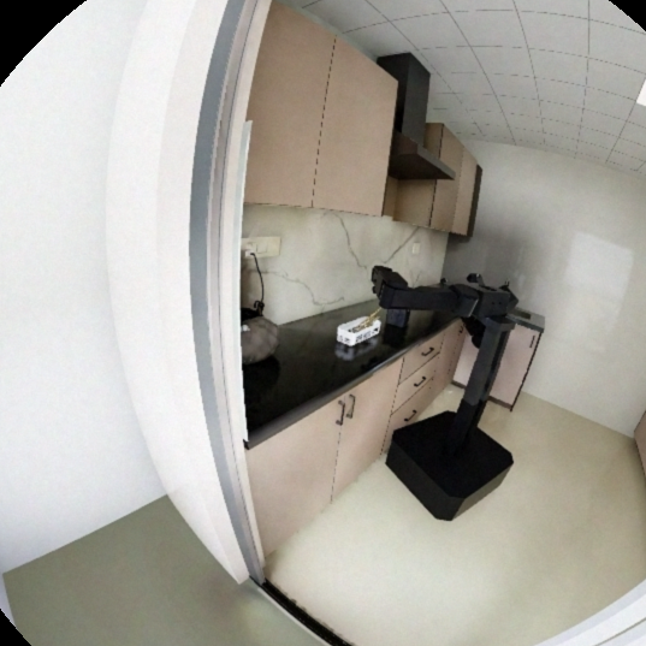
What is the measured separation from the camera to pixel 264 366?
1.082 metres

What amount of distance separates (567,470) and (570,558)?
0.827m

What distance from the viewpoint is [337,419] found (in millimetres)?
1099

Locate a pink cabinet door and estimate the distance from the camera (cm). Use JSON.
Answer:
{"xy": [448, 336], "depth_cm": 197.0}

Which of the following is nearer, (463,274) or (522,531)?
(522,531)

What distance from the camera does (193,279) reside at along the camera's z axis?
0.496 m

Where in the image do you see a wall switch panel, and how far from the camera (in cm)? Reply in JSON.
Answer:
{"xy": [272, 246], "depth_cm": 128.9}

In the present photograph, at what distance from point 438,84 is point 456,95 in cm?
19.1

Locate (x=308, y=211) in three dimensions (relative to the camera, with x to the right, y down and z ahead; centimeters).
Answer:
(-7.6, -54.3, 138.8)

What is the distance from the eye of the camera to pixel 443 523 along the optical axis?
1.249m

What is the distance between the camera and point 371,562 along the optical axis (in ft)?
3.467

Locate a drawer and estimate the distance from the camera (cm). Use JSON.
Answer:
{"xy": [406, 389], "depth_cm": 160.8}

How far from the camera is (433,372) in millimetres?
1966

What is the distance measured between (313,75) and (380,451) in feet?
6.150

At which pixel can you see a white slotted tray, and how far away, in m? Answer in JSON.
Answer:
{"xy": [350, 336], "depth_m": 1.287}

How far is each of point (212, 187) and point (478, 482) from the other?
163.8 centimetres

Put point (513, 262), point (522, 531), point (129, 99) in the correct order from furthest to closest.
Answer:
1. point (513, 262)
2. point (522, 531)
3. point (129, 99)

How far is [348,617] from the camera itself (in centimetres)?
78.9

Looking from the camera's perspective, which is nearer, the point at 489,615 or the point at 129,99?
the point at 129,99

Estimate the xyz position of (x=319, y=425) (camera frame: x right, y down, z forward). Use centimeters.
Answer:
(-1.6, 35.9, 101.2)

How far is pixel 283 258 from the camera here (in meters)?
1.369
